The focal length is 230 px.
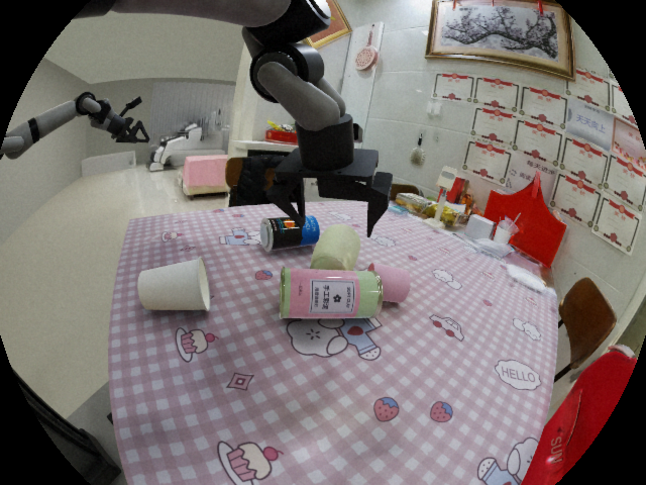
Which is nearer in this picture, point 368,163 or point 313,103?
point 313,103

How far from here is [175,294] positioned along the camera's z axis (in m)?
0.238

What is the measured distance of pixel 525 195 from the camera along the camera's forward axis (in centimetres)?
76.1

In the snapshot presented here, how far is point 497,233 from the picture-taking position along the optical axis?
727mm

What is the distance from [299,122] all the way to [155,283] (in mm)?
248

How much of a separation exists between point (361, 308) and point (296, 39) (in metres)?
0.307

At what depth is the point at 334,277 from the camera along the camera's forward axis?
0.960ft

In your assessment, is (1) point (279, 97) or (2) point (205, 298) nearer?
(1) point (279, 97)

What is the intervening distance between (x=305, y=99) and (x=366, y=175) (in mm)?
86

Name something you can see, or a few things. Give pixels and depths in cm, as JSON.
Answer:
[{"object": "cream stand", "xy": [448, 182], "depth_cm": 76.3}, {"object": "white paper cup", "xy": [157, 291], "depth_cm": 23.1}]

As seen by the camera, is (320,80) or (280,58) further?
(320,80)

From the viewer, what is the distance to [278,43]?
138 millimetres

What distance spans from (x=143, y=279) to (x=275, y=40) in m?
0.301

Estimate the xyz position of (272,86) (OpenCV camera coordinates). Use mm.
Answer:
(-41, -124, 153)

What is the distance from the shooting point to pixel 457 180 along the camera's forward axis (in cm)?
106.8

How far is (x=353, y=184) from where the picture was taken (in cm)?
21.3

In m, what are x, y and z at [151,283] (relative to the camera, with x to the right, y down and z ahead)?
(-0.214, 0.051, 0.231)

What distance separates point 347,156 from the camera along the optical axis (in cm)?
21.1
